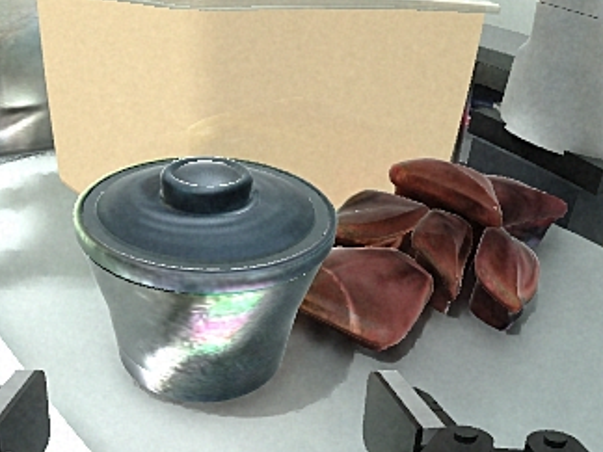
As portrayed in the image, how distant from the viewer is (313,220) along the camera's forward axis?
0.22m

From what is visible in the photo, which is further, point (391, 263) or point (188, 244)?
point (391, 263)

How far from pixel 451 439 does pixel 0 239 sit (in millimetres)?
305

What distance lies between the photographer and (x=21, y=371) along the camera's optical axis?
0.413 ft

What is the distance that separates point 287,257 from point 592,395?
0.596 ft

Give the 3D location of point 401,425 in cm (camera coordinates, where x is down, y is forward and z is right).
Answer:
(4.3, 11.9, 2.3)

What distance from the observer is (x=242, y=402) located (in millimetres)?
227

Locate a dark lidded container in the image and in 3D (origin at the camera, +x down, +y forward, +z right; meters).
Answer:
(214, 348), at (0.045, 0.201, -0.031)

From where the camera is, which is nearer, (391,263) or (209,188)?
(209,188)

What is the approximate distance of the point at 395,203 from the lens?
33.6cm

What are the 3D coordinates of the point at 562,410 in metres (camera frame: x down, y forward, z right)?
(0.085, 0.243, 0.128)

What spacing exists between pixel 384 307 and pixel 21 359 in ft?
0.56

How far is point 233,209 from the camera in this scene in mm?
207

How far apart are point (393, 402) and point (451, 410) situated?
12.8 cm

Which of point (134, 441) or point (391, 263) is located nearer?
point (134, 441)

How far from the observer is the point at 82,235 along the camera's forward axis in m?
0.19

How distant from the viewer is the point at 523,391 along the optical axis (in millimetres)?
252

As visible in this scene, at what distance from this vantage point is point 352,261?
11.31 inches
